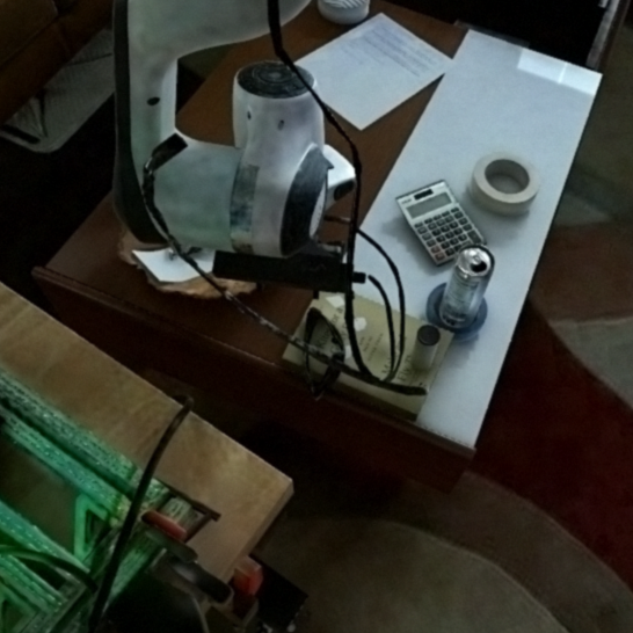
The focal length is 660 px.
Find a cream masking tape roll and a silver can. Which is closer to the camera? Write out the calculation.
Cream masking tape roll: at (487, 165), depth: about 115.3 cm
Silver can: at (456, 304), depth: about 95.8 cm
Compare the depths: 95.8 < 115.3
Answer: silver can
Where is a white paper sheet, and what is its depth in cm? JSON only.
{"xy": [332, 68], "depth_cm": 129.6}
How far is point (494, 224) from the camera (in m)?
1.14
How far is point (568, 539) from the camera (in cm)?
126.7
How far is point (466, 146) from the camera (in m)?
1.22
